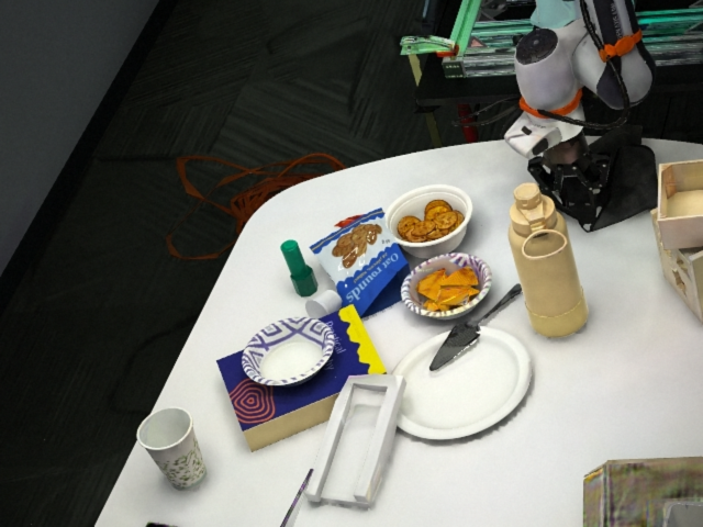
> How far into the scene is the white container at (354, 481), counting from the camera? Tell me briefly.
Depth: 2.82 metres.
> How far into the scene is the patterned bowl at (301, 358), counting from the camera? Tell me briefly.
Depth: 3.01 metres.
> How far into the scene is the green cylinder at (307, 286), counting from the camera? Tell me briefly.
Depth: 3.17 metres.
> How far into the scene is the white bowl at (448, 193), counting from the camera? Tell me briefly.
Depth: 3.22 metres.
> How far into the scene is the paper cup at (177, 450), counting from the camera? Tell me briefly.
Depth: 2.85 metres.
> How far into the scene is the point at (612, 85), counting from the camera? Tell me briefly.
Depth: 2.89 metres.
